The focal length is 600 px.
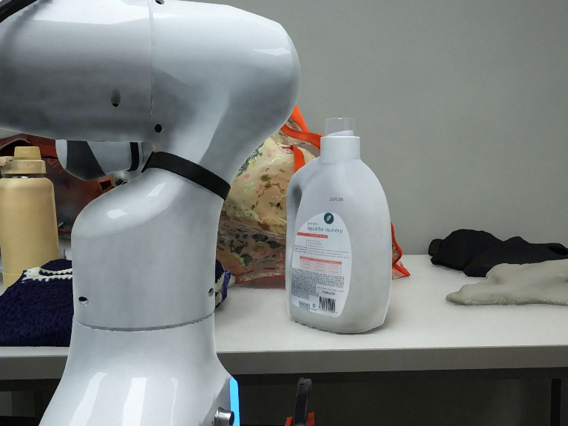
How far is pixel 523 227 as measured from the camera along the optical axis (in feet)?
5.027

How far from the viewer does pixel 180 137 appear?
44.7 cm

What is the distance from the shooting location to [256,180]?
41.56 inches

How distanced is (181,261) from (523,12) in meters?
1.347

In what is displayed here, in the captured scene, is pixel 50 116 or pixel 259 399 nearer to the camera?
pixel 50 116

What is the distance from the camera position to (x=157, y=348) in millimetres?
445

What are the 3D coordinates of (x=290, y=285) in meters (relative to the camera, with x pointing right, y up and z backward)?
(0.010, -0.110, -0.907)

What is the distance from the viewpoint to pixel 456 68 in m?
1.494

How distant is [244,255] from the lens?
1126 mm

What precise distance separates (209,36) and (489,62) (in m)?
1.222

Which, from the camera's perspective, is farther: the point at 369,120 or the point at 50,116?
the point at 369,120

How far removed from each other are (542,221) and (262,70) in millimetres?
1281

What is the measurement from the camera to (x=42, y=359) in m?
0.767

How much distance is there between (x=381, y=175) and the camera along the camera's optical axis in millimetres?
1515

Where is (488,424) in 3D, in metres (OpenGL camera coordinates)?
(0.544, -0.564, -1.578)

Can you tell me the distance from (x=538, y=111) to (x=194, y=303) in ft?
4.287

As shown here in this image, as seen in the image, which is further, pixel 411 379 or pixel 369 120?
pixel 369 120
